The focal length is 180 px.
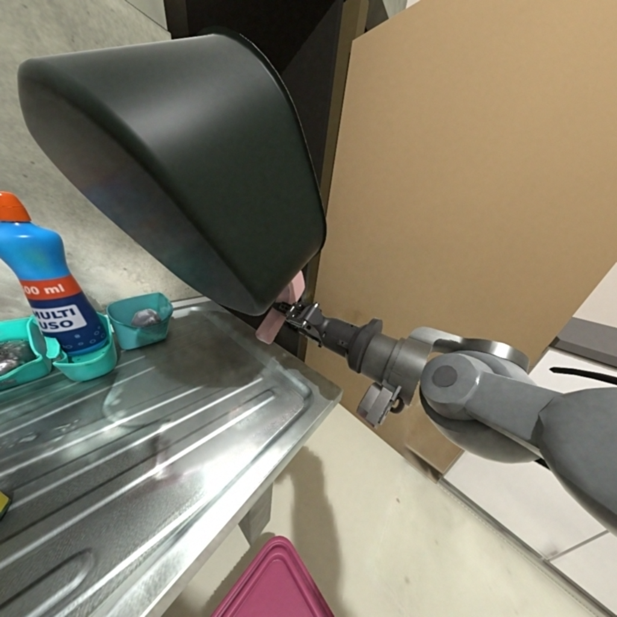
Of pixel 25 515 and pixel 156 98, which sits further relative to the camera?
pixel 25 515

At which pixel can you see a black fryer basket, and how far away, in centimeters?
[226,172], 12.1 centimeters

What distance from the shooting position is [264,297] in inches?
7.03

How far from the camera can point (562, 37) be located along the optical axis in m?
0.450

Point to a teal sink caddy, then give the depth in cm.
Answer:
(135, 336), 38.5 cm

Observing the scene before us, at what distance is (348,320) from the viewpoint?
3.533 feet

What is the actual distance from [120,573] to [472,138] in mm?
1119

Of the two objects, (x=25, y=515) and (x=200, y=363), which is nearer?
(x=25, y=515)

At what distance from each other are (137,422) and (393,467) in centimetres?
121.4

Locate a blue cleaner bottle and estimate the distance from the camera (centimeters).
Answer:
(29, 252), 26.1 centimeters

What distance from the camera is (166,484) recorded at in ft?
0.667

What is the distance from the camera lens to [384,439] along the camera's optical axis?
108.5cm

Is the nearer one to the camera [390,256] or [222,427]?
[222,427]

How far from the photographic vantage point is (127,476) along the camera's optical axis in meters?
0.204

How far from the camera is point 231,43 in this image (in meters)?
0.126

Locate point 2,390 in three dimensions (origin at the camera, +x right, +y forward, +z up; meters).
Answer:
(-0.459, 0.274, -0.123)

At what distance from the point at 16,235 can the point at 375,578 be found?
130.8 centimetres

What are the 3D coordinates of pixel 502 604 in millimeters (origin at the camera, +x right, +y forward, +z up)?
(676, 636, -1033)

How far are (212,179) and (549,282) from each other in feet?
2.923

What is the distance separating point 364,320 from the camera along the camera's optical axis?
100.5cm
